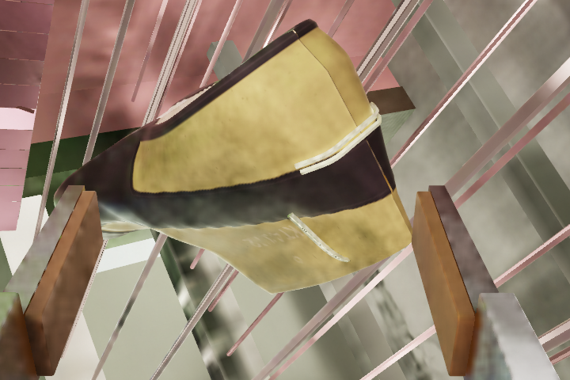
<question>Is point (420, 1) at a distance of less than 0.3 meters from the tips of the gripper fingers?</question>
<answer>No</answer>
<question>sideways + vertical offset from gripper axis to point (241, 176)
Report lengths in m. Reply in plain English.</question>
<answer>The alignment correction needed for point (241, 176) in the gripper frame is 0.008 meters to the left and 0.037 meters down.</answer>
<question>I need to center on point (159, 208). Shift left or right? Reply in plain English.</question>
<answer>Left, no doubt.</answer>
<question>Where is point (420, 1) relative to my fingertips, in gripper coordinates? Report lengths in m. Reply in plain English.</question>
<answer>Measured from the fingertips in the gripper frame, point (420, 1) lies 0.113 meters to the right, 0.058 meters down and 0.400 meters forward.</answer>
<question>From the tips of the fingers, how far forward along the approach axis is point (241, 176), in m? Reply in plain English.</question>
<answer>Roughly 0.088 meters.</answer>
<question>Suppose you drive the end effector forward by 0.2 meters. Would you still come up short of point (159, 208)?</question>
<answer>No</answer>
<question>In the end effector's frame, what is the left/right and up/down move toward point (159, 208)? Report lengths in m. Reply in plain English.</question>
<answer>Move the gripper 0.047 meters to the left and 0.073 meters down.</answer>
